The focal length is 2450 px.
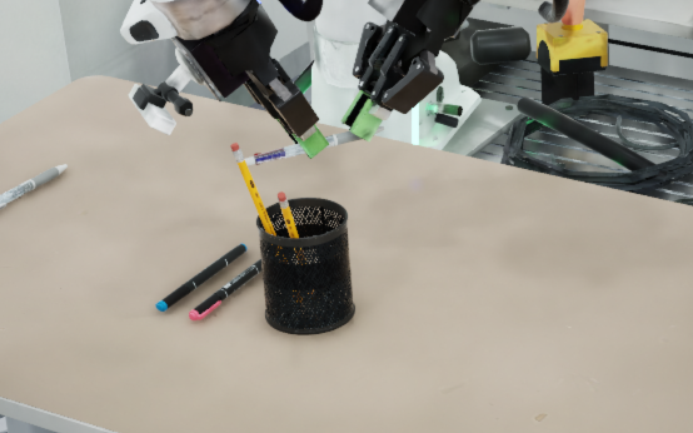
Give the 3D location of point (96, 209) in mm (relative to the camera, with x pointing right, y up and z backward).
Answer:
(-251, 7, -2470)

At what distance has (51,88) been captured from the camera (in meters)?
4.114

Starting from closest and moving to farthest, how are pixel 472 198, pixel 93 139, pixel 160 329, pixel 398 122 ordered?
1. pixel 160 329
2. pixel 472 198
3. pixel 93 139
4. pixel 398 122

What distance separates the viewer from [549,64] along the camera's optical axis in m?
2.884

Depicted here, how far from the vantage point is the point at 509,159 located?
111.79 inches

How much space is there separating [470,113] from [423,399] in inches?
33.65

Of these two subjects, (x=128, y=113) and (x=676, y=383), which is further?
(x=128, y=113)

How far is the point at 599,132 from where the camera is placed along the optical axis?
9.484ft

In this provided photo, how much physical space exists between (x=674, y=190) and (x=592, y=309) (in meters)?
0.553

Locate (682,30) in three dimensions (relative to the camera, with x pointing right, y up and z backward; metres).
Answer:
(0.411, 0.228, -3.009)

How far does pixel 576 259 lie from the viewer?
230.4 cm

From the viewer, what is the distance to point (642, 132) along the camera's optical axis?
288.5 cm

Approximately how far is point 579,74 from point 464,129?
0.153 meters

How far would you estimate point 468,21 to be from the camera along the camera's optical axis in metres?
3.129

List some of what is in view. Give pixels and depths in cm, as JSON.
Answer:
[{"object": "black mesh pen holder", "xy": [325, 273], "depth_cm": 218.8}, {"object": "yellow writing utensil", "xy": [265, 224], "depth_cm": 219.2}, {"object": "dark pen", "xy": [229, 255], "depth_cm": 233.7}]

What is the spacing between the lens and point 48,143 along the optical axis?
262.2 cm

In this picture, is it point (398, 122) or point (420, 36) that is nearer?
point (420, 36)

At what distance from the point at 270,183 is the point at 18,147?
0.993 ft
